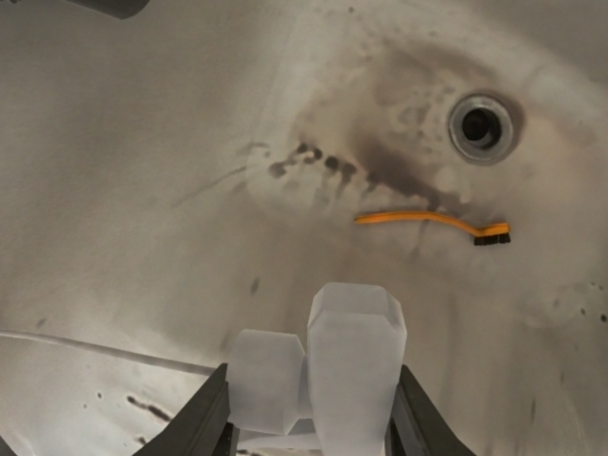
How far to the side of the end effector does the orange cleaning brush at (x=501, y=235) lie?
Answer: Right by 171 millimetres.
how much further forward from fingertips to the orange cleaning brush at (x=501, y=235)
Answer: 198 millimetres.
